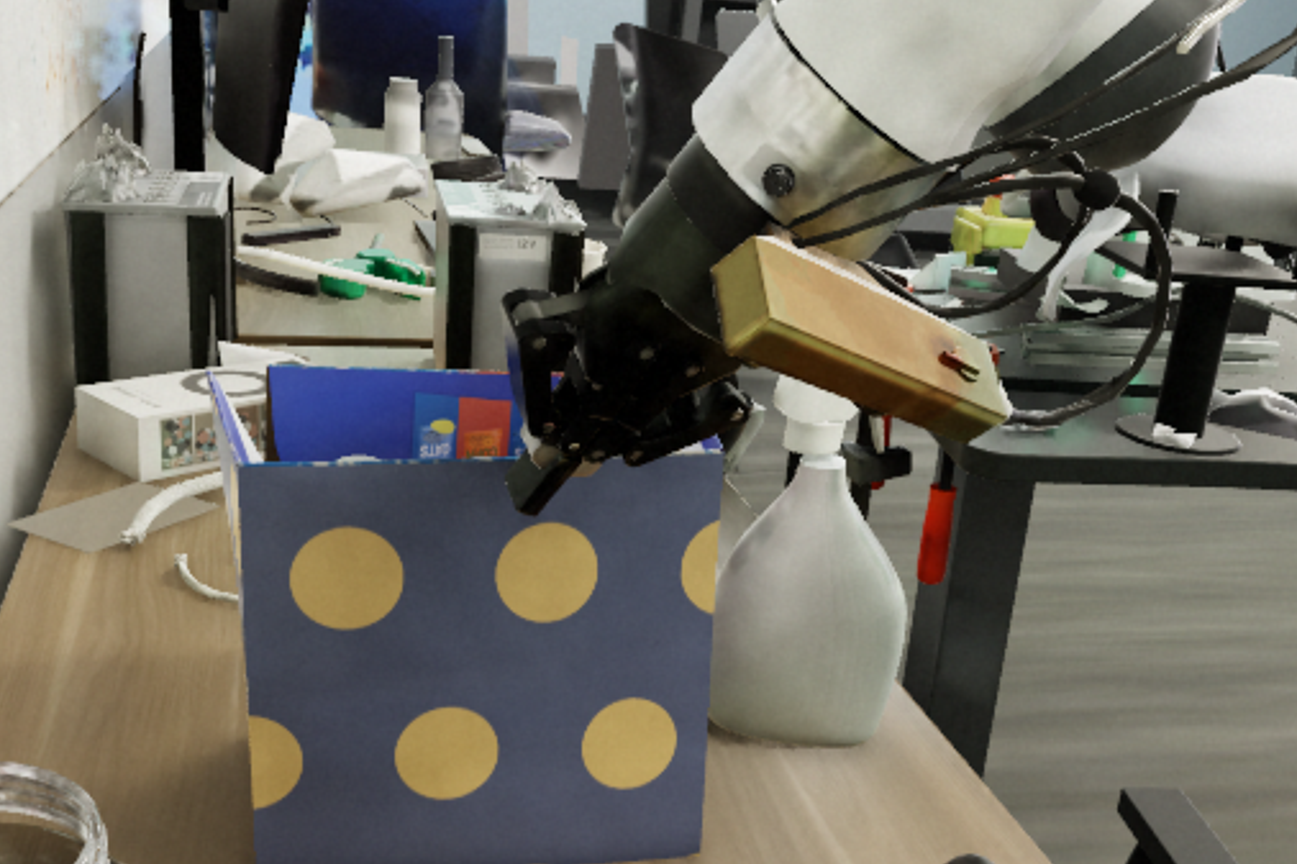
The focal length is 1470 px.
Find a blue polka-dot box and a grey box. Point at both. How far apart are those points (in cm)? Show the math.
Blue polka-dot box: pixel (493, 685), depth: about 75.0 cm
Grey box: pixel (137, 226), depth: about 138.2 cm
Offset across the image: about 55.0 cm
Depth offset = 138.2 - 75.0 = 63.2 cm
Straight-line distance = sqrt(offset across the image^2 + depth offset^2) = sqrt(55.0^2 + 63.2^2) = 83.8 cm
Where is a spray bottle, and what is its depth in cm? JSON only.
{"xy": [824, 655], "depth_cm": 91.4}
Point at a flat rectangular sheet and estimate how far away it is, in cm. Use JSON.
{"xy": [101, 511], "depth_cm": 120.5}
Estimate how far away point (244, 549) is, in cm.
68.9
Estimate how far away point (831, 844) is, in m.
0.842
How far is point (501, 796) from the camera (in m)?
0.772
